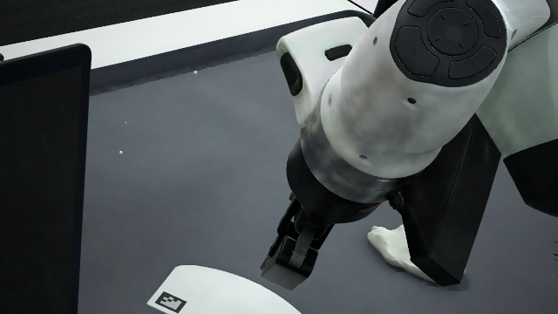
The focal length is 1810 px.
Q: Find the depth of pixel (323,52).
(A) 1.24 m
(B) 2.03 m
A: A
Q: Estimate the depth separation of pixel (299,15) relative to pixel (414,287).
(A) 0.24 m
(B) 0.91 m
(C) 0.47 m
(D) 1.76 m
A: C
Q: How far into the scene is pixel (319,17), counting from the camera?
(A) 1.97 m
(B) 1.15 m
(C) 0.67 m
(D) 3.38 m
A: A
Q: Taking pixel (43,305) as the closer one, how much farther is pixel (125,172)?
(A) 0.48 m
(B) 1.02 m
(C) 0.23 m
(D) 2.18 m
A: A
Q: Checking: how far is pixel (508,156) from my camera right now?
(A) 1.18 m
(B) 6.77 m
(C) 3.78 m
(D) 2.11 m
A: A
